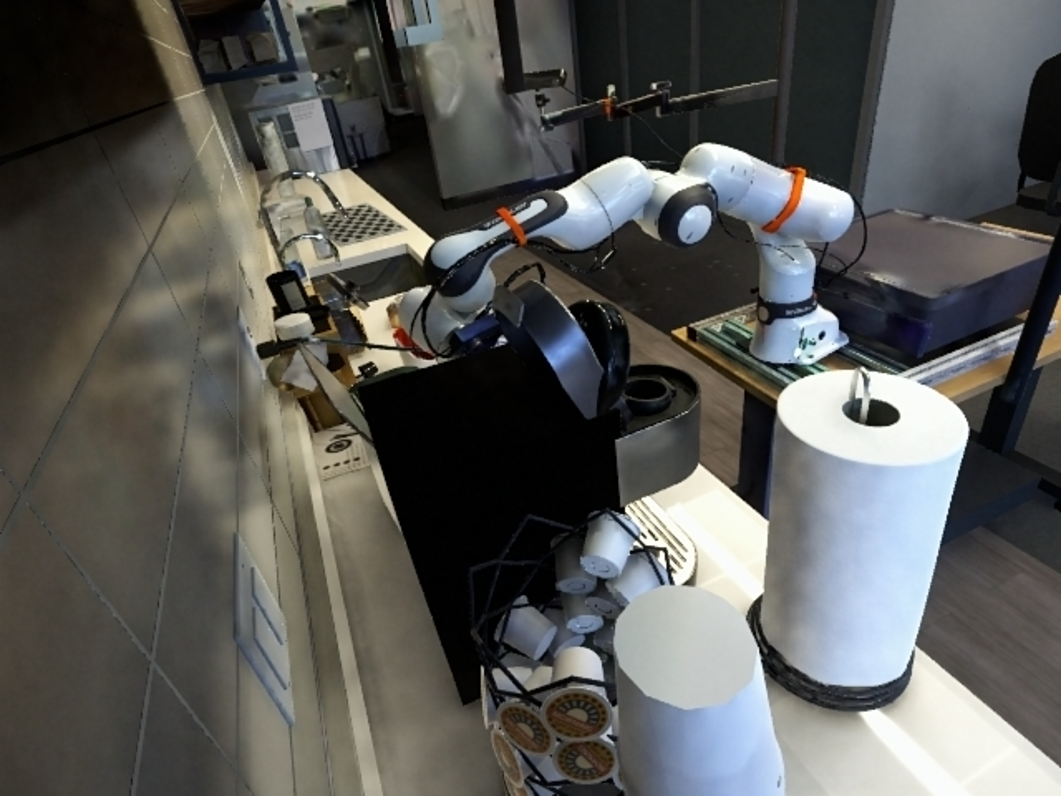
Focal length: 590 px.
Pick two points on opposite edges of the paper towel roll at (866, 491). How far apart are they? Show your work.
True size ≈ 31.2 cm
Endpoints: (852, 686), (875, 371)
Apparent size = √((875 - 852)² + (686 - 371)²) = 316 px
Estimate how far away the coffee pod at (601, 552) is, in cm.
55.0
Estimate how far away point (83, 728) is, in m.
0.212
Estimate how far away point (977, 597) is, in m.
1.649
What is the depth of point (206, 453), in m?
0.499
